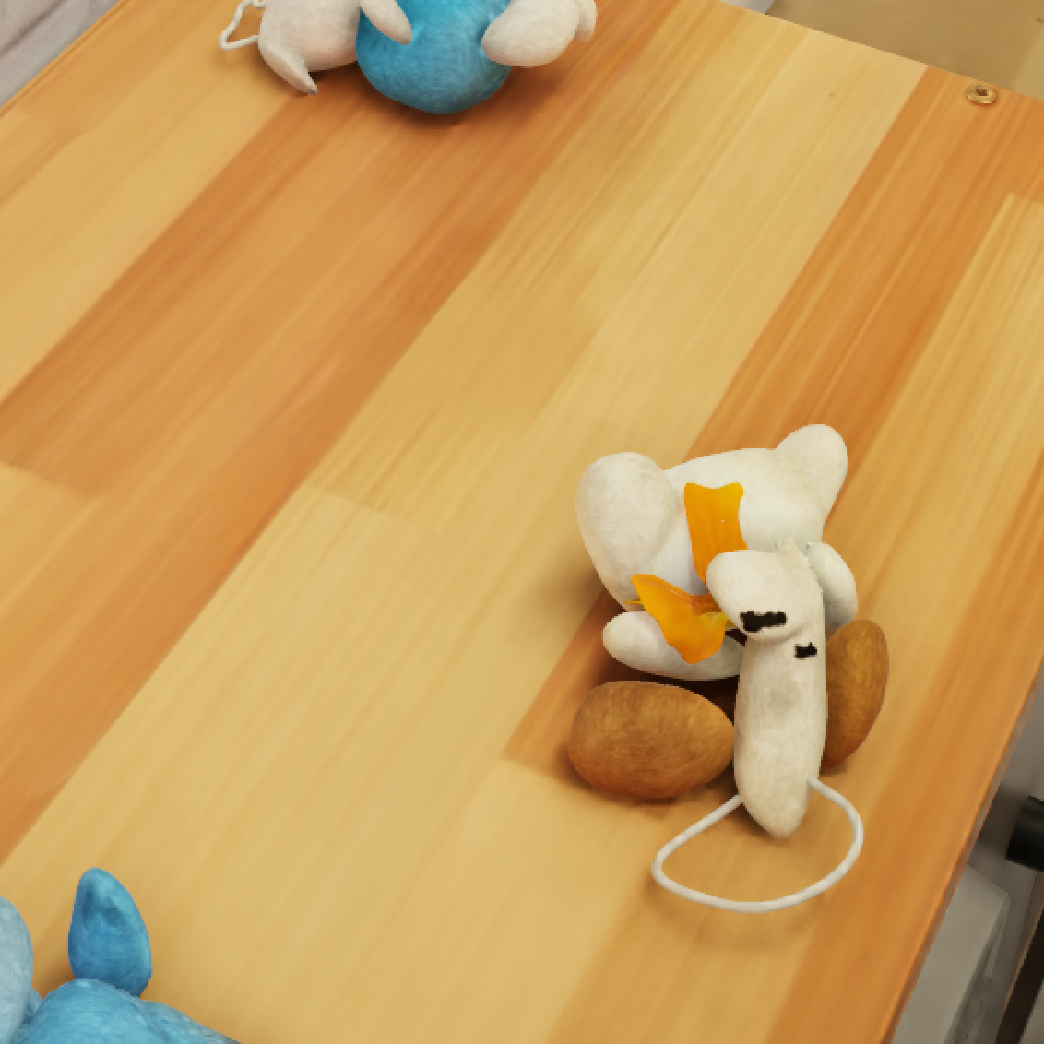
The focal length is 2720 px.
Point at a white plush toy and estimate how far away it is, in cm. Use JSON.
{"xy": [694, 574], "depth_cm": 46.2}
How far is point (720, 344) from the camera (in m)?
0.54
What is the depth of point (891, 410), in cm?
53.1
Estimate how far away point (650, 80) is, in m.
0.61
